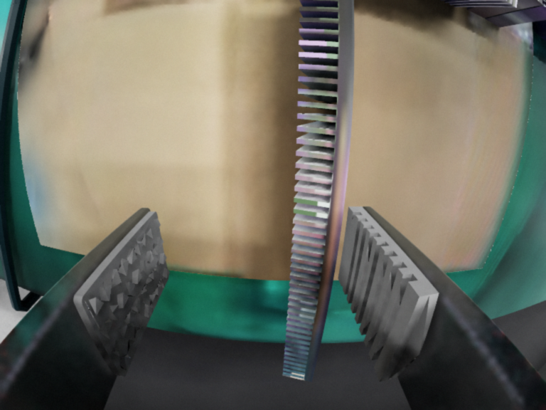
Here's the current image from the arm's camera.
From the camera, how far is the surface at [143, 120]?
4.1 inches
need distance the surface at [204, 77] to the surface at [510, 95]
6.8 inches
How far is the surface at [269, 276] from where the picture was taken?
5.3 inches
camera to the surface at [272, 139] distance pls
4.3 inches
